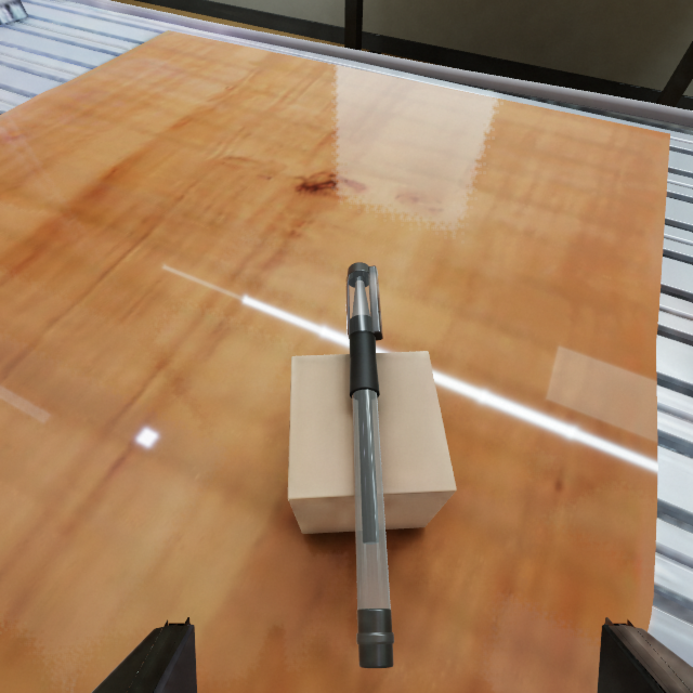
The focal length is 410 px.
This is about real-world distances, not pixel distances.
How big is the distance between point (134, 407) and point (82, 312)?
8.6cm

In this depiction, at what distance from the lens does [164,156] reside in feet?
1.205

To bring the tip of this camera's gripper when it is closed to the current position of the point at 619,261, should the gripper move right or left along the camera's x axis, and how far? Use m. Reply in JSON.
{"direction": "right", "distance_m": 0.188}

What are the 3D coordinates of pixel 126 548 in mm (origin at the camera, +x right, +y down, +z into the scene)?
(-101, 92, 186)

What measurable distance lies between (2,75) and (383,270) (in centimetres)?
51.2

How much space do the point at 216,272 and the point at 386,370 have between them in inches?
6.78

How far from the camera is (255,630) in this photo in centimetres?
16.9

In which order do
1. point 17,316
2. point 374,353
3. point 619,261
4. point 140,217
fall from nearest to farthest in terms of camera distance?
point 374,353
point 17,316
point 619,261
point 140,217

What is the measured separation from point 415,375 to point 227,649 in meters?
0.135

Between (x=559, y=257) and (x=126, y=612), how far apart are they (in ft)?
1.088

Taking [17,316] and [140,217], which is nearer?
[17,316]

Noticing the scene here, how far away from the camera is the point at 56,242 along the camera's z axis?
0.989ft

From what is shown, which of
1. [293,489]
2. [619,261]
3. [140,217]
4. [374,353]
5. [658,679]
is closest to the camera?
[658,679]

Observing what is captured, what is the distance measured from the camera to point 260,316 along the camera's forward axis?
26.4 centimetres

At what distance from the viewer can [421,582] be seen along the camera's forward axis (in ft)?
0.589

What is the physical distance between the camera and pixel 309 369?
0.546 ft

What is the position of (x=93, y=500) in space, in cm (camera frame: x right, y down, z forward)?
(-12.3, 7.5, 19.7)

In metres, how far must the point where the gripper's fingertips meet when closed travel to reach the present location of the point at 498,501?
0.104

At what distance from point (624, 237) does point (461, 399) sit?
0.203 m

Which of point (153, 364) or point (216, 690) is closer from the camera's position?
point (216, 690)

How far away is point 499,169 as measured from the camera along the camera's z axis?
36.2 cm

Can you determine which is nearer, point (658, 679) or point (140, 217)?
point (658, 679)

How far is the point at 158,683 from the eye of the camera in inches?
3.13

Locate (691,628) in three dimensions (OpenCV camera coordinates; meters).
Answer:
(0.146, 0.119, 0.172)

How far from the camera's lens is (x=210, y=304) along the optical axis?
26.9 centimetres

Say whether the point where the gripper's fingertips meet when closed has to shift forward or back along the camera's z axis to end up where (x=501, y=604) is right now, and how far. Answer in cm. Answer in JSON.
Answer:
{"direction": "forward", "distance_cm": 5.8}

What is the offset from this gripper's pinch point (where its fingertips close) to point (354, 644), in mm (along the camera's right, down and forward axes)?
(-9, 51, 50)
